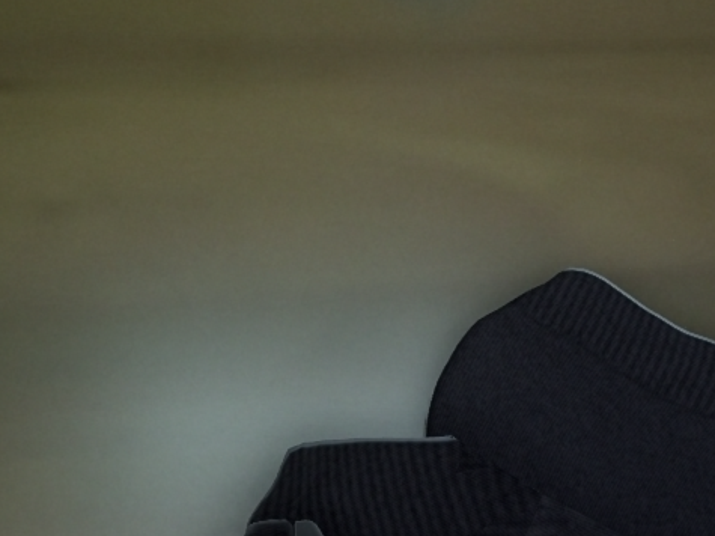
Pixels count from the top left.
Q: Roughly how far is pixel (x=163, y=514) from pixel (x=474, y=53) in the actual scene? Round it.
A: Approximately 15 cm
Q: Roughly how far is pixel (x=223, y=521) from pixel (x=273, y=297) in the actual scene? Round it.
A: Approximately 5 cm
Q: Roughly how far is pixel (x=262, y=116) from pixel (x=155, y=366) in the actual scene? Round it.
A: Approximately 7 cm
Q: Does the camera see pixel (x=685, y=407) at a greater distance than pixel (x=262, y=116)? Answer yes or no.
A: No
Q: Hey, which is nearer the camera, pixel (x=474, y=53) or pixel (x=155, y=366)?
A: Pixel (x=155, y=366)
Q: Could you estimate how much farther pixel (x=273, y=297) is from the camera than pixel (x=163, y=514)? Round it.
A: Approximately 2 cm
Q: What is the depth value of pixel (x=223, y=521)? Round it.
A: Approximately 13 cm
